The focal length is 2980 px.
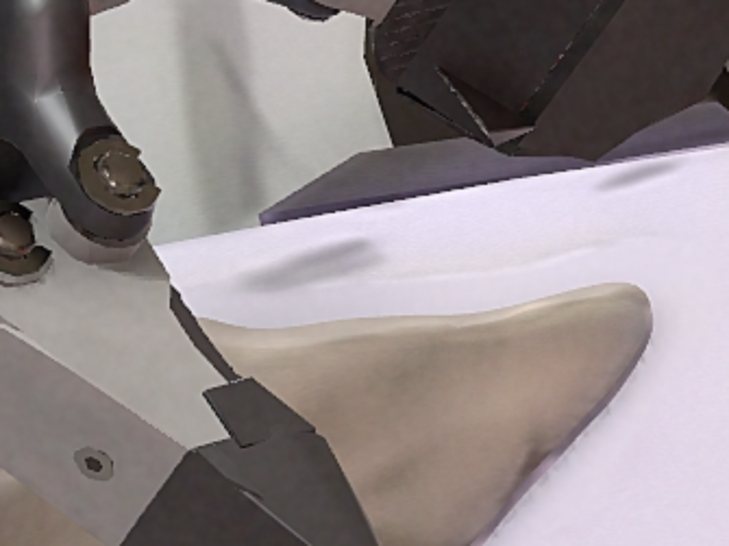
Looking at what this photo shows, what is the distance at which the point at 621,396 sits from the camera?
716mm

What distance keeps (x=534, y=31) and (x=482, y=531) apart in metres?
0.301

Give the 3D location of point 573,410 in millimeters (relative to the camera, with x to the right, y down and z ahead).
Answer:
(50, 33, 707)

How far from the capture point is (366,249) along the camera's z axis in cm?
82.3

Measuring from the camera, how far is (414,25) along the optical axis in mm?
382

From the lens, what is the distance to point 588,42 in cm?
37.6

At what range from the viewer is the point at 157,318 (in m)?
0.298

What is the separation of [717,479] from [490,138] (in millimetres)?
299

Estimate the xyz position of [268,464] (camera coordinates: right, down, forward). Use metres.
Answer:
(-0.009, 0.019, 0.292)

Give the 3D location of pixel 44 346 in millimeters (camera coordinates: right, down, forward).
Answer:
(-31, 7, 290)

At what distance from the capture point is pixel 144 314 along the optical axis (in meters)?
0.297

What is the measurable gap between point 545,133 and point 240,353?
384 mm

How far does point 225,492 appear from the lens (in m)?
0.290

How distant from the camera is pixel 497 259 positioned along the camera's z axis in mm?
799

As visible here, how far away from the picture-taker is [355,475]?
0.696 m

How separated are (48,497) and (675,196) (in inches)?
20.61

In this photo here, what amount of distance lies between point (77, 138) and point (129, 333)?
20 millimetres
